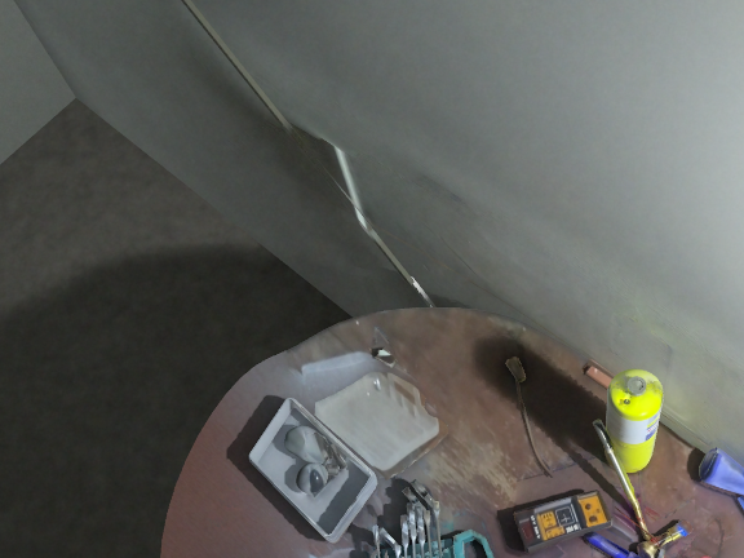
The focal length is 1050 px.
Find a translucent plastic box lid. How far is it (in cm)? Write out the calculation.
Location: (381, 416)
Edges: (284, 497), (404, 380)
Apparent size = √((404 − 284)² + (497 − 380)²) = 168 px
True size ≈ 26.4 cm
Distance = focal length × true size / apparent size = 1050 × 26.4 / 168 = 165.0 cm
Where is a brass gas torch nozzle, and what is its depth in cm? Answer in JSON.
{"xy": [681, 528], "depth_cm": 149.4}
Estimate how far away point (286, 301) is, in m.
2.683
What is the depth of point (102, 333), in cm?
274.0
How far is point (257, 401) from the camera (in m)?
1.742
